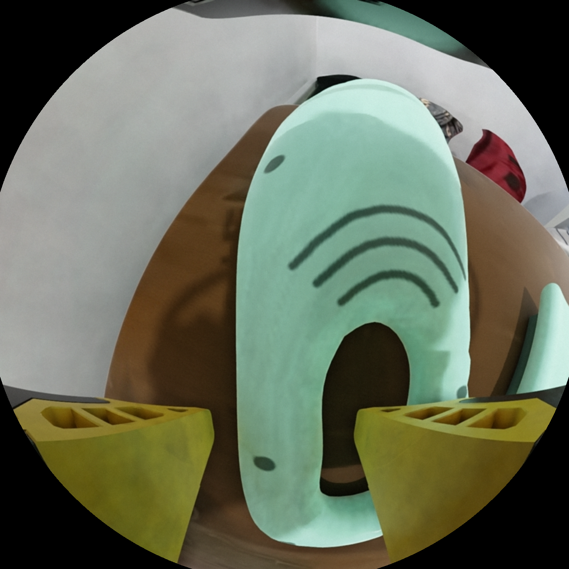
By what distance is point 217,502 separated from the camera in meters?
0.062

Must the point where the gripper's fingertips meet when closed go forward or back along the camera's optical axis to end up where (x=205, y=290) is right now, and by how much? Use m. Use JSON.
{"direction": "forward", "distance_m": 0.045}

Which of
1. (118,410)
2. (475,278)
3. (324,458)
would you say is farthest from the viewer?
(475,278)

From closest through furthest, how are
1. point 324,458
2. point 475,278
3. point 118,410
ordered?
point 118,410 → point 324,458 → point 475,278

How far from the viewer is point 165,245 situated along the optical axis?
4.60 inches

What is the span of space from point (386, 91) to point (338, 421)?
0.465 feet

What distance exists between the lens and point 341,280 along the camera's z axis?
46mm

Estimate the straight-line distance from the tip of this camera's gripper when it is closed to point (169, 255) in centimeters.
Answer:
11.3

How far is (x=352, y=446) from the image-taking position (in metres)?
0.074

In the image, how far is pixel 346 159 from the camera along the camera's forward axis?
0.134ft

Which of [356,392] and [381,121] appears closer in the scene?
[381,121]

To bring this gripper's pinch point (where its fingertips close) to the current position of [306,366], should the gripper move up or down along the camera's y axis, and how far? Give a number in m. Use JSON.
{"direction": "up", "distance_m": 0.029}

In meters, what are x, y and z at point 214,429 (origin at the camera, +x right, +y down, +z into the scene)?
(-0.034, 0.071, 0.080)

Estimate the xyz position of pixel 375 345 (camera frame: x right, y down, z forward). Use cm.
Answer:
(4.5, 3.0, 9.2)

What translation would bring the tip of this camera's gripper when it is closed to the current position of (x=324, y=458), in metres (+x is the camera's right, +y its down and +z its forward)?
(0.020, 0.034, 0.013)

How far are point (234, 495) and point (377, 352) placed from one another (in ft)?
0.355

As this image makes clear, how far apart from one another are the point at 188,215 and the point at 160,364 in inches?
3.78

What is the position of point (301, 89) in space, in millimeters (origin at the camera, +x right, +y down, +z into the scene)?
(37, -419, 302)

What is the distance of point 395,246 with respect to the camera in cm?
4.3

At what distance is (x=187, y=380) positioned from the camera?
8.9 centimetres

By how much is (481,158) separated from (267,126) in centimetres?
38.1

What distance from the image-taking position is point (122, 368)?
9.0 centimetres

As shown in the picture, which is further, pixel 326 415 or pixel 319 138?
pixel 326 415

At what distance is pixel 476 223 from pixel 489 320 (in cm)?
8.6

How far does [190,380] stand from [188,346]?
17mm

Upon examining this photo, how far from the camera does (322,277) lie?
0.150 feet

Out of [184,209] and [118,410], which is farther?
[184,209]
